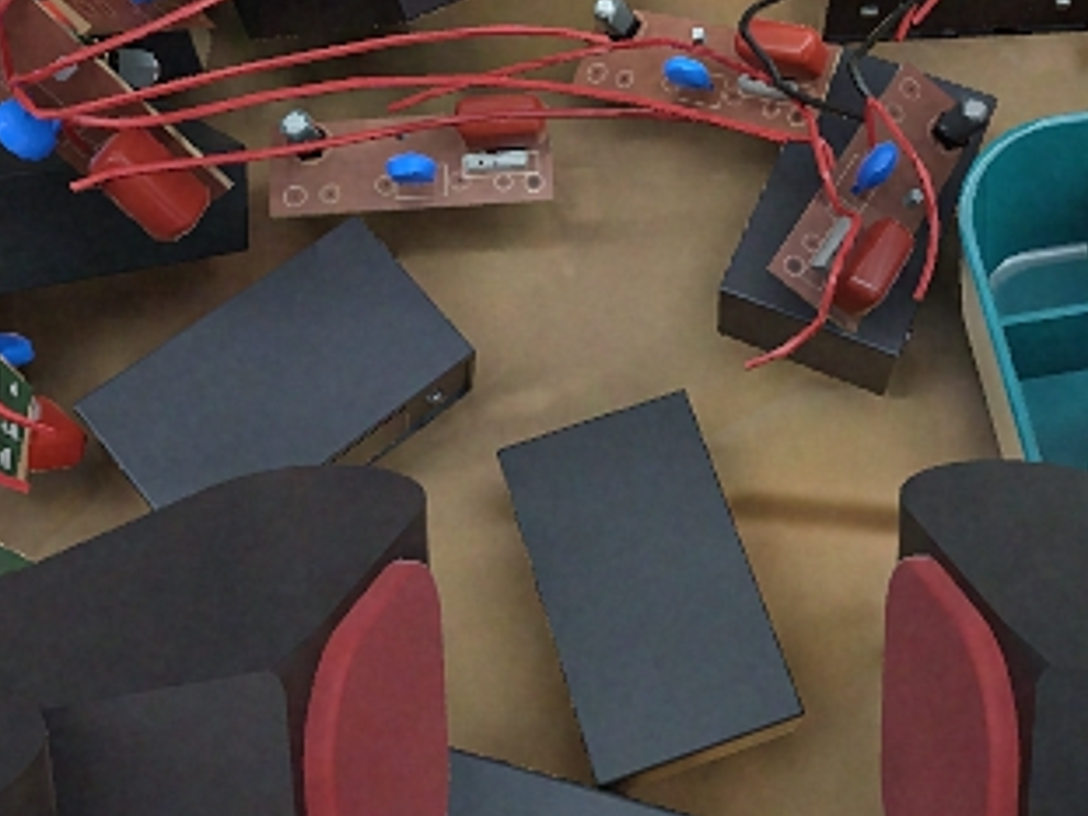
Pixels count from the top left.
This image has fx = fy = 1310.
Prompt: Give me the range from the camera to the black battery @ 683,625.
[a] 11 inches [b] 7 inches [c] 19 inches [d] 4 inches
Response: b

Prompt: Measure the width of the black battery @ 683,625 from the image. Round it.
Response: 1 inch

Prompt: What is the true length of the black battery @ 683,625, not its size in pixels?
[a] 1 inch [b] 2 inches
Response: b

